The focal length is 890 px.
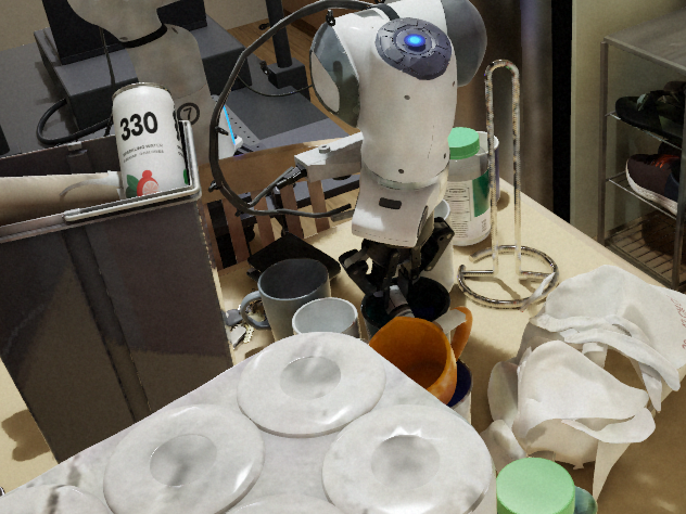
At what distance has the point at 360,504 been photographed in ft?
1.744

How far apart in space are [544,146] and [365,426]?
6.161 ft

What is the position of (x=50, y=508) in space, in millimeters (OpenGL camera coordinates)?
(-182, -157, -563)

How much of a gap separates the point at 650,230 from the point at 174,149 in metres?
2.047

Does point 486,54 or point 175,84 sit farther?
point 486,54

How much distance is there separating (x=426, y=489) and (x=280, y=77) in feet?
4.826

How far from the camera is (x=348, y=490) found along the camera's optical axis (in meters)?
0.542

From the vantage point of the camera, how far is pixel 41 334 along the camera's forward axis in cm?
81.2

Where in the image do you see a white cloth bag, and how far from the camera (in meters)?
(536, 398), 0.868 meters

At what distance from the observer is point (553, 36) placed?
7.255ft

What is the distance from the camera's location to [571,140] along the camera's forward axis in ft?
7.824

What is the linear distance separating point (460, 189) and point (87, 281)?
0.573 metres

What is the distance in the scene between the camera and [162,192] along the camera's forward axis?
75.7 centimetres

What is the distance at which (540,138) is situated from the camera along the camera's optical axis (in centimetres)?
232.4

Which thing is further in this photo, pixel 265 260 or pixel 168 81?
pixel 168 81

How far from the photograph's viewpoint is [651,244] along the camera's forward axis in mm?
2515

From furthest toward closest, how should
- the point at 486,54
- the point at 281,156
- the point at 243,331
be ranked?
1. the point at 486,54
2. the point at 281,156
3. the point at 243,331

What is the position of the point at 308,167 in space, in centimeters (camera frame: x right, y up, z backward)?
(-3.5, 9.2, -92.6)
